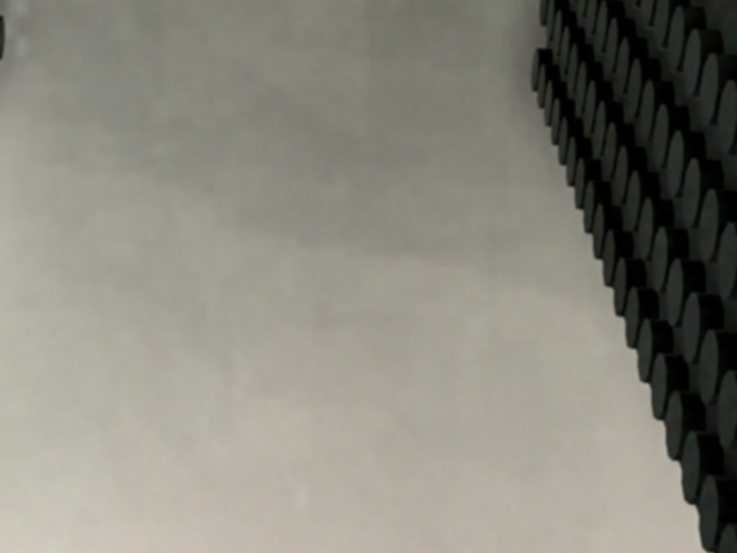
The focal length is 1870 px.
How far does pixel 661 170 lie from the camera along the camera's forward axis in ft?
0.313

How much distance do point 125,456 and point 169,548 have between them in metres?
0.010

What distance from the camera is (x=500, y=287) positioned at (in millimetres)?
158

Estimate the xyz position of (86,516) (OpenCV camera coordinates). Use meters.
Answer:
(-0.025, 0.021, 0.166)

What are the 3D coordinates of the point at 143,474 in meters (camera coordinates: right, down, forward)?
(-0.020, 0.018, 0.164)

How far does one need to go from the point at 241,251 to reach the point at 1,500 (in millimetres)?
33

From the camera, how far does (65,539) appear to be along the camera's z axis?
6.56 inches

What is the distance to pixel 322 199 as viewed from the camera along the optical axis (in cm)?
15.5

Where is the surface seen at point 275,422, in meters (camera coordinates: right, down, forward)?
(-0.008, 0.013, 0.163)

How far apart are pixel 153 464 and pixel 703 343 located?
91mm

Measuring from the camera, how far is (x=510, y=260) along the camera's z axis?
0.157 m

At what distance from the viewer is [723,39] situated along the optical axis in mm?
85

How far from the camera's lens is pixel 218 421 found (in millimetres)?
162

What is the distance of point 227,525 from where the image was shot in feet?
0.546

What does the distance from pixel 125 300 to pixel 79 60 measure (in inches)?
0.83

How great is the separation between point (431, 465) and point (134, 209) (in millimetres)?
35

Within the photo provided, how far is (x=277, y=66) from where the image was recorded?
0.493 ft

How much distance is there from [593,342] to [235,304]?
0.101 feet
